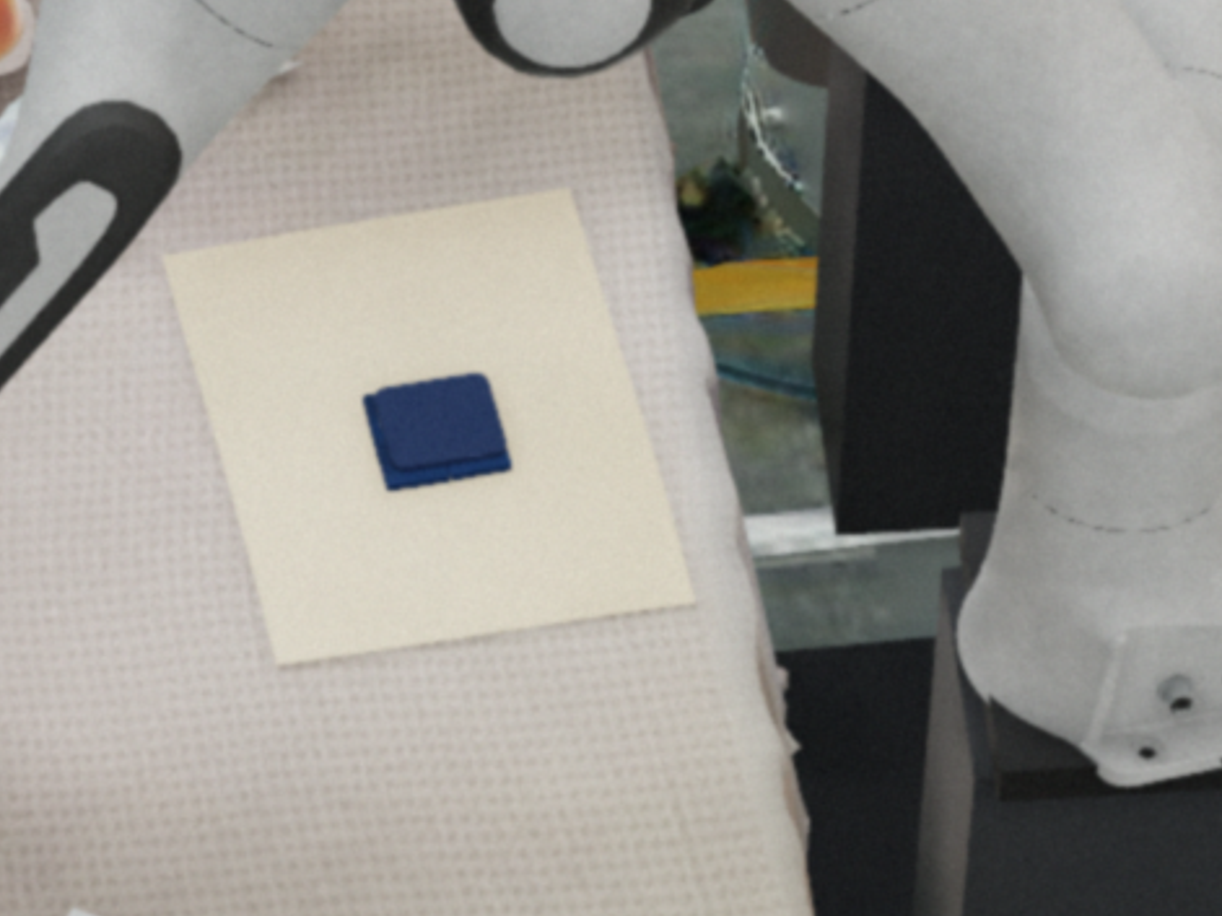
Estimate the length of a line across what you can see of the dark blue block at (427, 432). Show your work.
True span ≈ 6.6 cm
Opposite edges: (373, 442), (500, 419)
Span in the image = sqrt((500 - 373)^2 + (442 - 419)^2) = 129 px
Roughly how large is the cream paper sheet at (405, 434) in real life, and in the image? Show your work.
True span ≈ 21.8 cm
Opposite edges: (228, 484), (627, 373)
Span in the image = sqrt((627 - 228)^2 + (484 - 373)^2) = 414 px
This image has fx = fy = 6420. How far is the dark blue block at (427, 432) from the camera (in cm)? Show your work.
Depth = focal length * true span / span in the image = 6420 * 6.6 / 129 = 328.5 cm
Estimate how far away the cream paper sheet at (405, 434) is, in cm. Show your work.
Depth = focal length * true span / span in the image = 6420 * 21.8 / 414 = 338.1 cm
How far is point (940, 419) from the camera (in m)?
3.676
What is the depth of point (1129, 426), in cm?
298.2
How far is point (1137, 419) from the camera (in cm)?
297.9
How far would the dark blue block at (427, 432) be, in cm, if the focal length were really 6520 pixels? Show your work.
Depth = focal length * true span / span in the image = 6520 * 6.6 / 129 = 333.6 cm
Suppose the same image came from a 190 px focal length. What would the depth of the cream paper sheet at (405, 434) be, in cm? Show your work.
Depth = focal length * true span / span in the image = 190 * 21.8 / 414 = 10.0 cm
